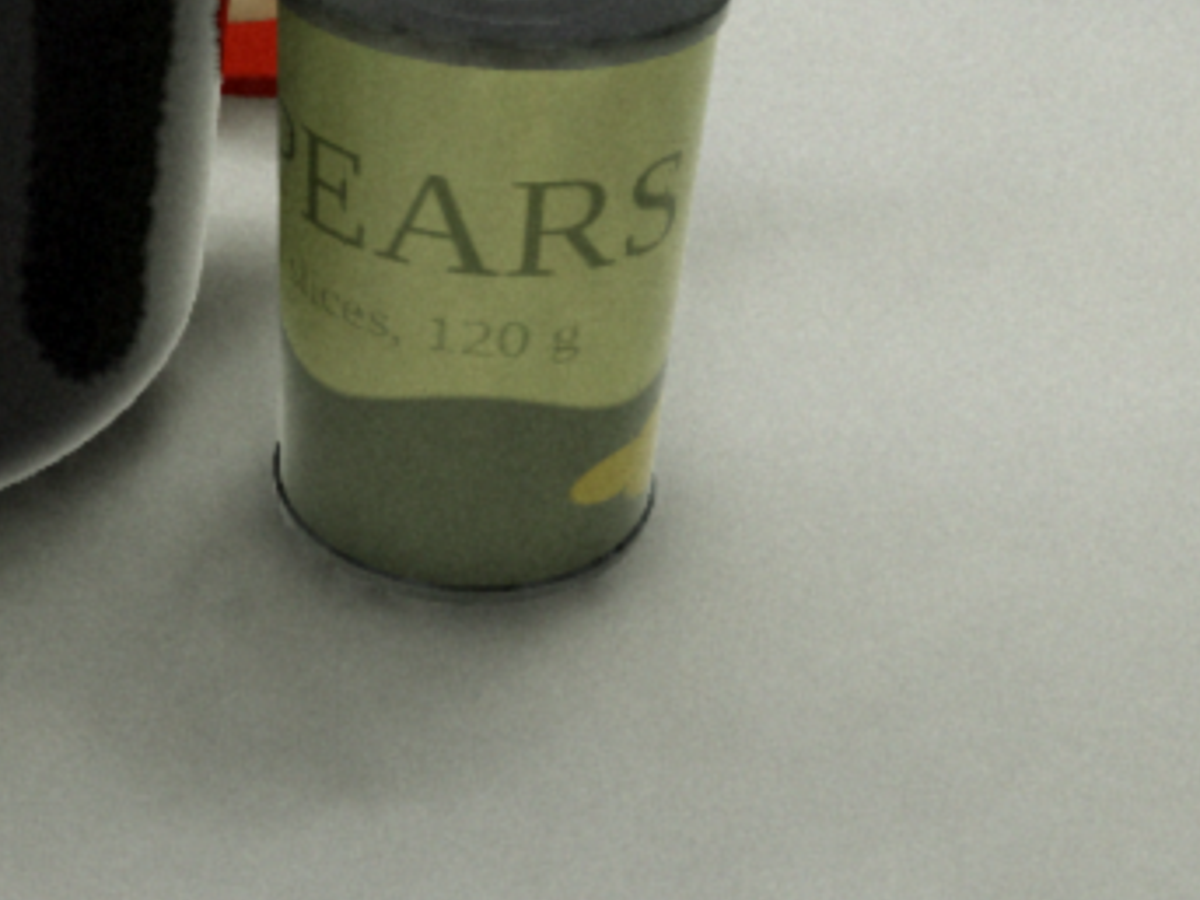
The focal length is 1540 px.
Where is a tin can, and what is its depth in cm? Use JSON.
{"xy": [442, 407], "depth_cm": 14.8}
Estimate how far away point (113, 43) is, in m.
0.142
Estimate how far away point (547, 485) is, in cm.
15.4
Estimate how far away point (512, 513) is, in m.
0.155
